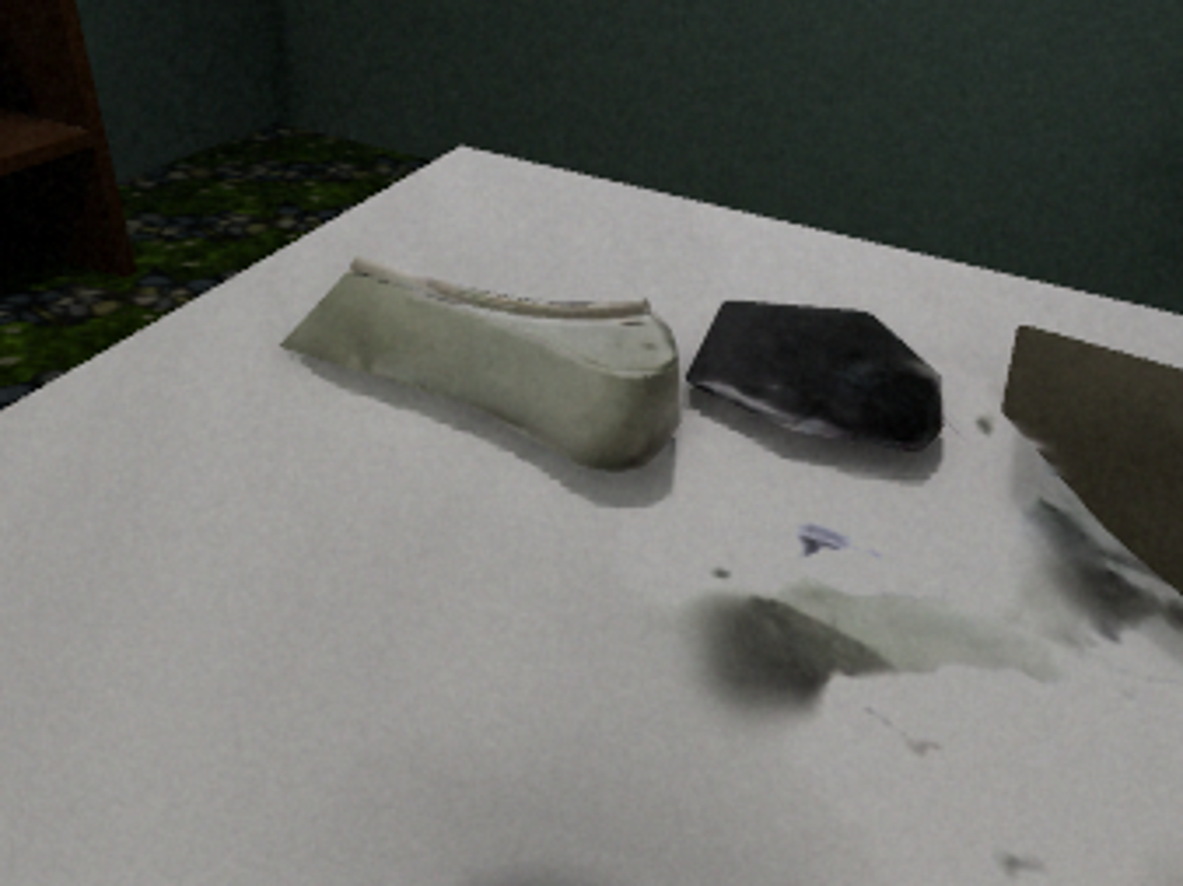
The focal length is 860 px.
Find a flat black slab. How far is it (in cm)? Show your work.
Pixel: (855, 365)
Edge pixels: (700, 348), (941, 390)
Apparent size = sqrt((941 - 700)**2 + (390 - 348)**2) = 245 px
True size ~ 11.0 cm
Distance from the camera = focal length * true size / apparent size = 860 * 11.0 / 245 = 38.6 cm
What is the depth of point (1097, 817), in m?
0.230
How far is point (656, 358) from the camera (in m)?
0.318
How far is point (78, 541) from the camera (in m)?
0.258
